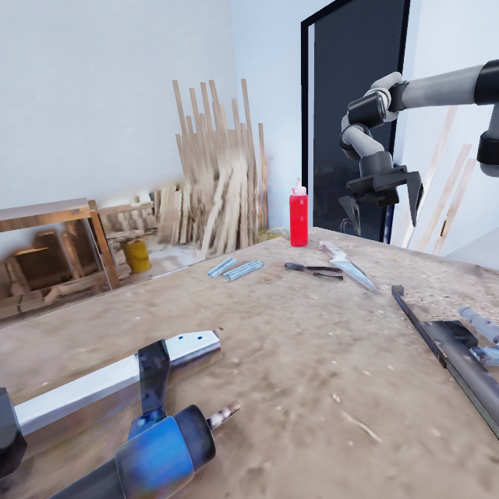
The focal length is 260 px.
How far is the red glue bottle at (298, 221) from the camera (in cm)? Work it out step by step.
Real size ≈ 16.3 cm
Opposite edges: (298, 195), (298, 247)
Apparent size = 247 - 195 = 52 px
Depth = focal length × real size / apparent size = 260 × 16.3 / 52 = 81.5 cm
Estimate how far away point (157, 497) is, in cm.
22.4
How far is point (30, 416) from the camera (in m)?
0.31
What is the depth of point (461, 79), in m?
0.59
